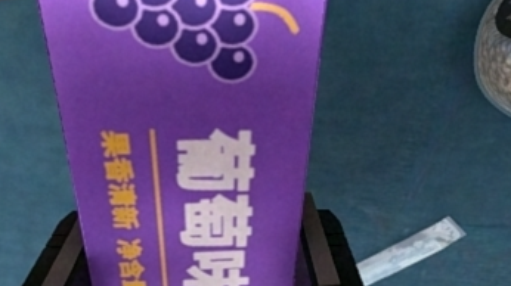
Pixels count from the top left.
To center the gripper on the long thin white packet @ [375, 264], go left or right?
[1] left
[2] right
2
If the hand keeps moving straight where it points, how far until the fingertips are level with the long thin white packet?
[1] 4cm
[2] 14cm
[3] 7cm
[4] 2cm
2
